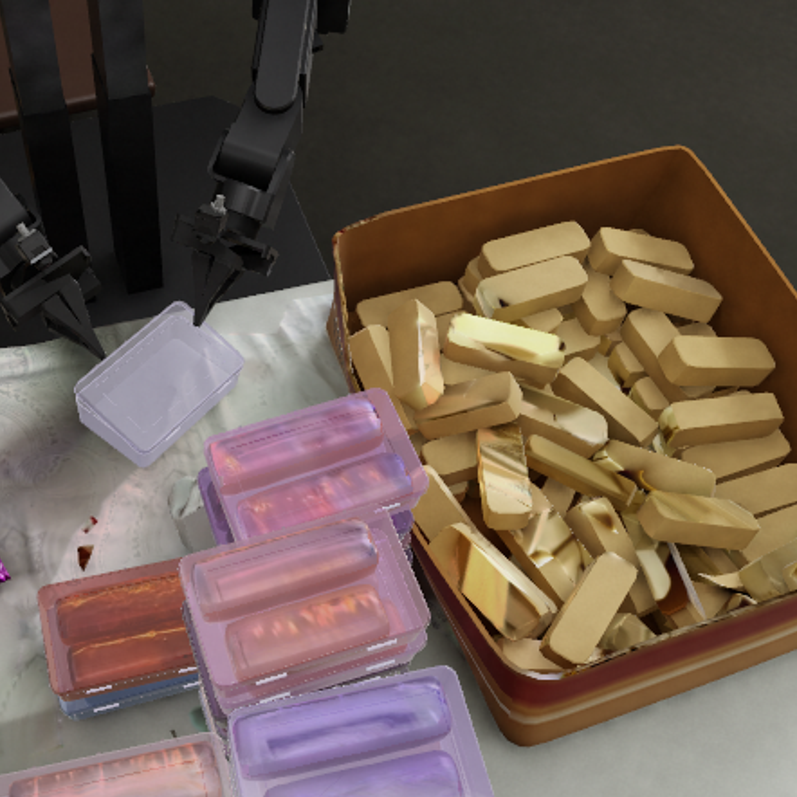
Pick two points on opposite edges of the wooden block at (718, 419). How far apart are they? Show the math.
Real size ≈ 11.8 cm
Edges: (660, 426), (782, 413)
Apparent size = sqrt((782 - 660)^2 + (426 - 413)^2) = 123 px
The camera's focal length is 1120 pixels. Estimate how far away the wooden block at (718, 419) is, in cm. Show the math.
Depth = focal length * real size / apparent size = 1120 * 11.8 / 123 = 107.4 cm
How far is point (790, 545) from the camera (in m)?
1.013
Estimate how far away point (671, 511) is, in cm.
101.2
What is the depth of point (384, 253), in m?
1.146
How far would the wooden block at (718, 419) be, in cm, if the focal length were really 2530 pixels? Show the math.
Depth = focal length * real size / apparent size = 2530 * 11.8 / 123 = 242.7 cm
